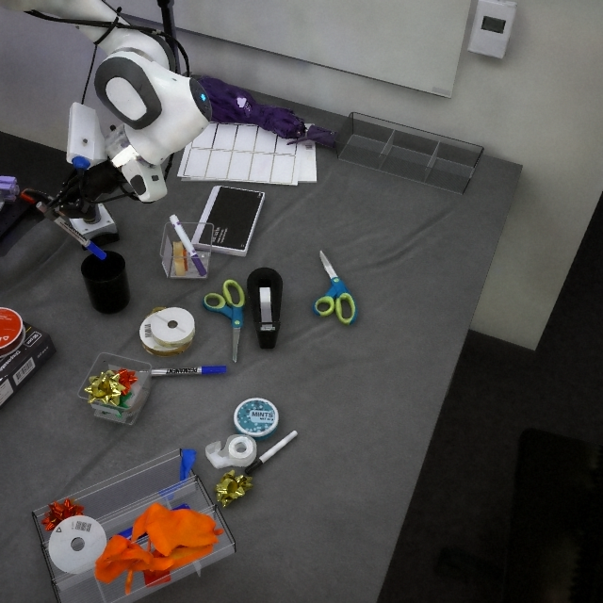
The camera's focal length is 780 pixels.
Q1. Find the distance between the empty clear sectioned container at [459, 157] and the camera.
A1. ~6.1 ft.

Q2. How far back is point [41, 123] relative to the purple umbrella at [219, 92], as seen by the camera?
A2. ~1.9 ft.

Q3. Depth estimate for the white label sheets at [242, 155], please.
A3. ~6.1 ft.

Q4. Is point [212, 300] set back farther from the camera than the crumpled orange material at [192, 528]?
A4. Yes.

Q5. What is the depth value of point [257, 464]?
A5. ~4.3 ft.

